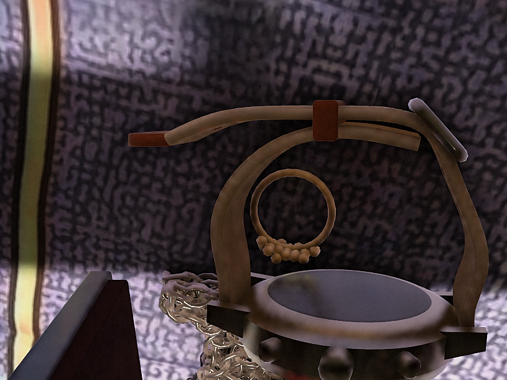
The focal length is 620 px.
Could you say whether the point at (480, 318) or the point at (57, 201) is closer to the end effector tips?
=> The point at (480, 318)
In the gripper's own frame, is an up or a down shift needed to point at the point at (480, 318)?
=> Down
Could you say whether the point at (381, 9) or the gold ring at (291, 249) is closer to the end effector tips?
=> The gold ring at (291, 249)
